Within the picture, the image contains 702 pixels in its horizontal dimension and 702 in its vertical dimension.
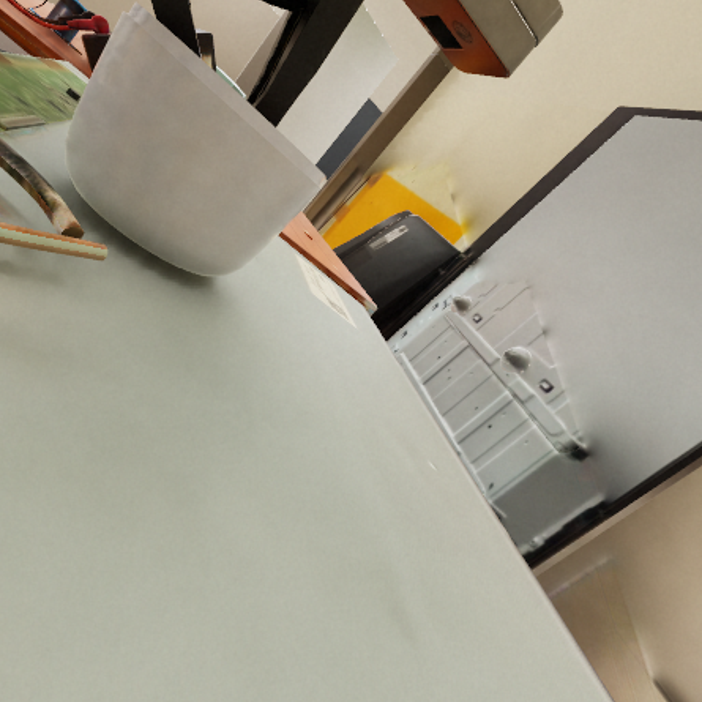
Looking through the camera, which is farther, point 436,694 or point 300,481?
point 300,481

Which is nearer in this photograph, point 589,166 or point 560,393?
point 560,393

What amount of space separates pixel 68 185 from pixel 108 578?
0.137m

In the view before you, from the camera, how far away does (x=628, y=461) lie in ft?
1.287

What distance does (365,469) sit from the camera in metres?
0.153

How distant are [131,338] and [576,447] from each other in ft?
1.388

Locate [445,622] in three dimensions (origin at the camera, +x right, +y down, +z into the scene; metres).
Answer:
(0.024, 0.070, 0.118)

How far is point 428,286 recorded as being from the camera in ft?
2.485

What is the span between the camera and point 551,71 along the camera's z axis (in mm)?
902

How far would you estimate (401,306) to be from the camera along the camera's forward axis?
2.489 ft

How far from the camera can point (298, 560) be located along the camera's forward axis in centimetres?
9.3

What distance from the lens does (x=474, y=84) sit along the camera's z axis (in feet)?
3.638

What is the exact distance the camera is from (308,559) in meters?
0.096

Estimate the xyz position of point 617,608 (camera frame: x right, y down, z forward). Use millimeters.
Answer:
(232, 223, 398)

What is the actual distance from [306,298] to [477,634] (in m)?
0.205

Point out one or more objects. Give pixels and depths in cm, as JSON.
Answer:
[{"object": "white round container", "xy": [158, 108], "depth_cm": 11.9}]

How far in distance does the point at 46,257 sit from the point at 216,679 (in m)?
0.099

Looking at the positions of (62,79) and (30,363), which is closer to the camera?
(30,363)
